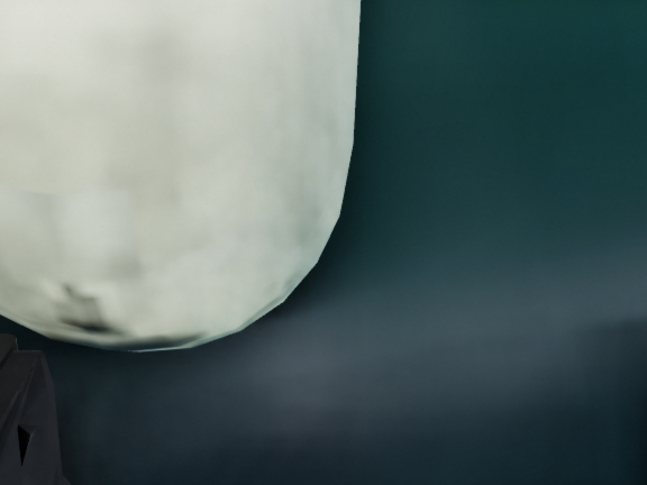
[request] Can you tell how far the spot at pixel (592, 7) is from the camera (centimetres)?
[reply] approximately 9 cm
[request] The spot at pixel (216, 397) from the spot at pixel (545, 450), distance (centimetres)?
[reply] approximately 3 cm
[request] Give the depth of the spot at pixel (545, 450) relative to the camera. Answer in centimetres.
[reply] approximately 8 cm
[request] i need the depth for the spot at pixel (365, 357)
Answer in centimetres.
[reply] approximately 8 cm
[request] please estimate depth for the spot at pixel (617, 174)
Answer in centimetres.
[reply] approximately 8 cm
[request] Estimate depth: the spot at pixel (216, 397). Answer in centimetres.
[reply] approximately 8 cm
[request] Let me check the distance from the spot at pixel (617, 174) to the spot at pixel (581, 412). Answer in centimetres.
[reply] approximately 2 cm
